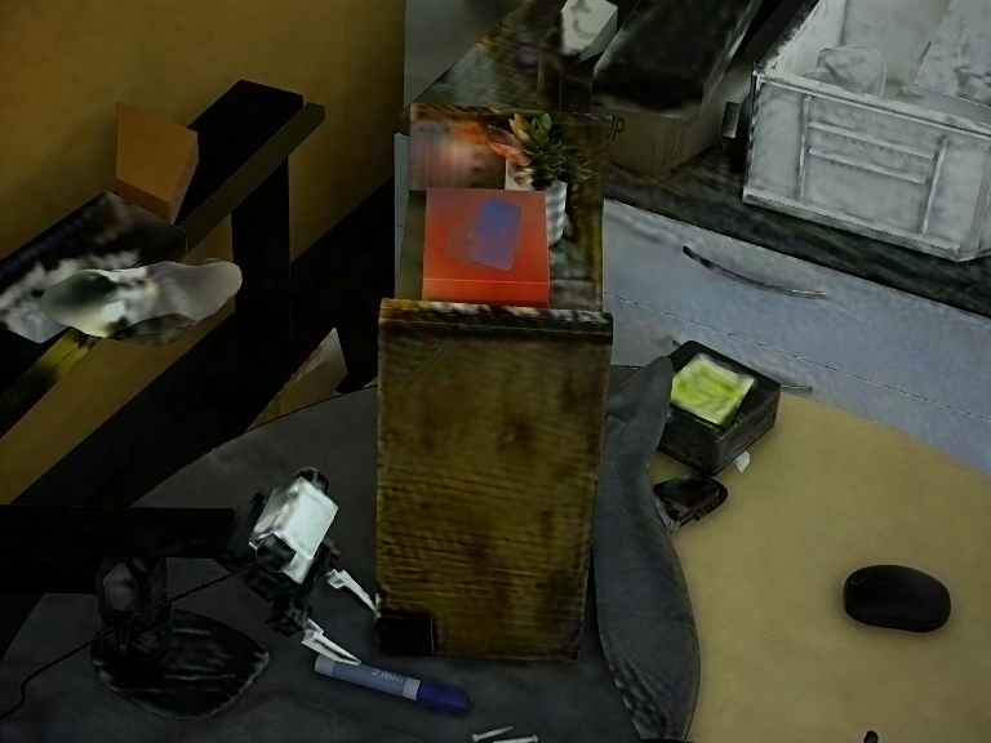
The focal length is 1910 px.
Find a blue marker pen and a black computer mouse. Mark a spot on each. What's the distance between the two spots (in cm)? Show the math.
Blue marker pen: at (453, 703), depth ~ 156.4 cm
Black computer mouse: at (892, 587), depth ~ 166.7 cm
Gap across the image ~ 38.9 cm
Depth gap = 166.7 - 156.4 = 10.3 cm
Distance = sqrt(gap across the image**2 + depth gap**2) = sqrt(38.9**2 + 10.3**2) = 40.2 cm
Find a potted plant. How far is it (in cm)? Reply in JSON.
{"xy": [538, 163], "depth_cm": 160.3}
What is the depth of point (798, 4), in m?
2.795
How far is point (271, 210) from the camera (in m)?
2.736
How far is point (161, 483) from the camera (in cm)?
177.3
